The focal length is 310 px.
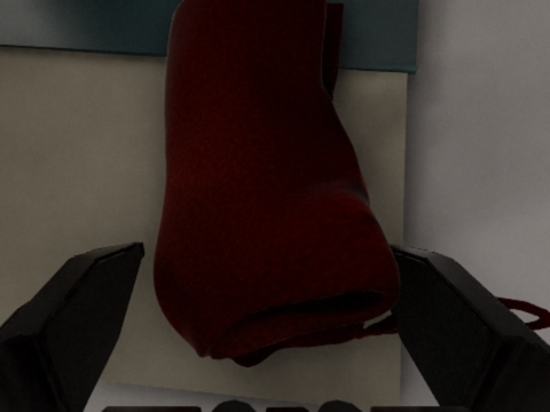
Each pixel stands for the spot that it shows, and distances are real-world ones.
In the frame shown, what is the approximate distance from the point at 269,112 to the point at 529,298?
0.459ft

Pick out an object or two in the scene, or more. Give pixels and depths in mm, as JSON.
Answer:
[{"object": "dark red cloth", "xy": [313, 258], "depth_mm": 76}]

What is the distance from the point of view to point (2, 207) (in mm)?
123

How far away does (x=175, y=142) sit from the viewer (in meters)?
0.11

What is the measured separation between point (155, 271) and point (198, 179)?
0.124ft

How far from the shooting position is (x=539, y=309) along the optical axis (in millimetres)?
75

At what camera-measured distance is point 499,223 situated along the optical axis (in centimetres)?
14.9

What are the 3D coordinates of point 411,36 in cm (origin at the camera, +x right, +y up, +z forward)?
(6.1, 7.6, 14.4)

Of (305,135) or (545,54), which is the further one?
(545,54)

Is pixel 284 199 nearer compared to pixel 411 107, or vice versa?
pixel 284 199

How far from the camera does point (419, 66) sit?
15.7cm

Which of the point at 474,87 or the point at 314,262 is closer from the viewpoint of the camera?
the point at 314,262

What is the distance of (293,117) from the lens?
104 mm

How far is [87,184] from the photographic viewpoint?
12.7cm

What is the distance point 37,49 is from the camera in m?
0.14

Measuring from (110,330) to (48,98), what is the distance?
0.378 ft

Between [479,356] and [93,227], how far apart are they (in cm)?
13.5

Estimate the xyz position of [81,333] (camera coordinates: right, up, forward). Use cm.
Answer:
(-4.4, -2.9, 6.5)
